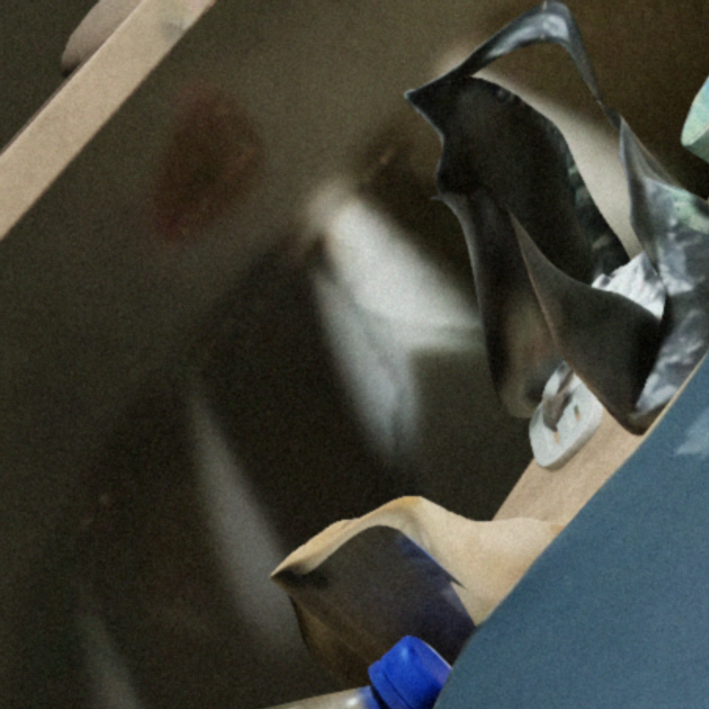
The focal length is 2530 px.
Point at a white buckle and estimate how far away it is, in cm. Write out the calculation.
Pixel: (556, 412)
Endpoints: (541, 403), (583, 445)
Size in the image = sqrt((583 - 541)^2 + (445 - 403)^2) = 59 px
Actual size: about 2.4 cm
Depth = focal length * actual size / size in the image = 2530 * 2.4 / 59 = 102.9 cm
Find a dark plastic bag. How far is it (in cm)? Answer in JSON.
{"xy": [496, 171], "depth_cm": 106.3}
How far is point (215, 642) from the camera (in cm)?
110.7
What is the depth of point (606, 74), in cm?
127.9
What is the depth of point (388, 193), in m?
1.20
